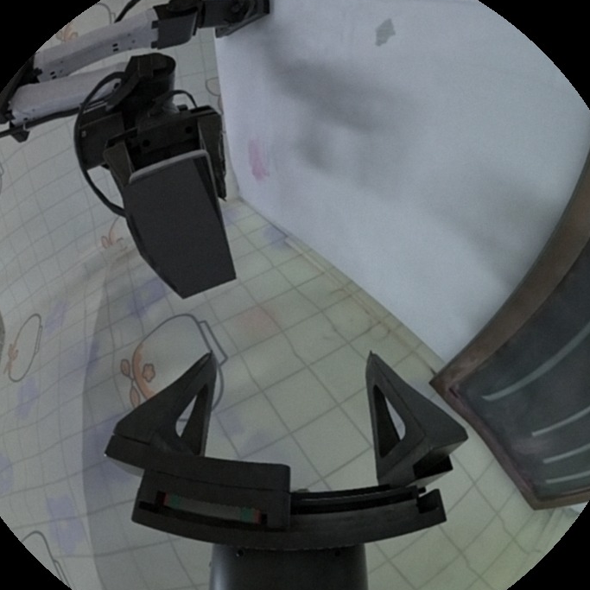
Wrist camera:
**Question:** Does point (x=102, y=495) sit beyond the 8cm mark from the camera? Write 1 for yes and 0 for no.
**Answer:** 1

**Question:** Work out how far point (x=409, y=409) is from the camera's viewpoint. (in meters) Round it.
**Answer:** The camera sees point (x=409, y=409) at a depth of 0.09m.

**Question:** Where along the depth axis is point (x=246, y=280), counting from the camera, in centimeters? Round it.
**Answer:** The estimated depth of point (x=246, y=280) from the camera is 45cm.

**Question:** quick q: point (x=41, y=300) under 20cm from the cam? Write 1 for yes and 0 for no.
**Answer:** 0

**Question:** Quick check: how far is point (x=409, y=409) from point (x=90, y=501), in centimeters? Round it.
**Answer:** The actual distance between point (x=409, y=409) and point (x=90, y=501) is close to 43cm.

